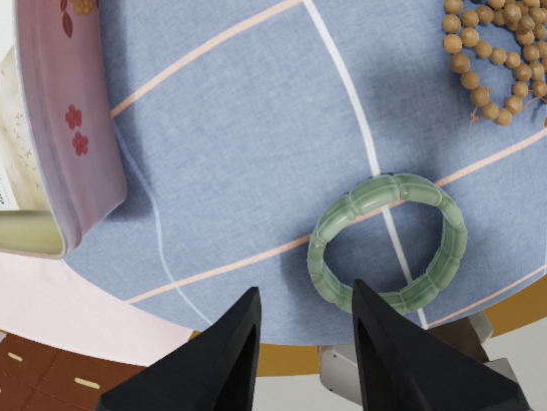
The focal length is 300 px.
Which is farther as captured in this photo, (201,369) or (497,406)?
(201,369)

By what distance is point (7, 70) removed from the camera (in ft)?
0.34

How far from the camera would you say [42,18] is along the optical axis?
6.6cm

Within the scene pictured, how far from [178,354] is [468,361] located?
0.07m

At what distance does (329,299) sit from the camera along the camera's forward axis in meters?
0.12

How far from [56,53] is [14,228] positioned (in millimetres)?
104

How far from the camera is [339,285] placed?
132 millimetres

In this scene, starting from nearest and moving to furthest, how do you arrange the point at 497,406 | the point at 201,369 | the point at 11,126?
the point at 497,406, the point at 201,369, the point at 11,126

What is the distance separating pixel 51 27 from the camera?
7.1 cm

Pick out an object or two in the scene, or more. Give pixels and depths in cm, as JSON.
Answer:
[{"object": "green jade bracelet", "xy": [384, 195], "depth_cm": 10.0}, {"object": "pink tin box", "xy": [88, 159], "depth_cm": 10.2}]

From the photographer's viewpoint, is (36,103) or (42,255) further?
(42,255)

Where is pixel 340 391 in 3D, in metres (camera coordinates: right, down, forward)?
(0.175, 0.513, 0.690)

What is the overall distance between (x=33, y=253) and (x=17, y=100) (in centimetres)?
8.7

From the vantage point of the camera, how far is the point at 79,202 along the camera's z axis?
97 millimetres

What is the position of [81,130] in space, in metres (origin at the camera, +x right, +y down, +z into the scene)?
(-0.076, -0.028, 0.097)

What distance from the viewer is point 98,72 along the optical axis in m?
0.10

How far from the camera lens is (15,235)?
0.372 feet

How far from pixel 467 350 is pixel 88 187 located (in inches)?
23.09
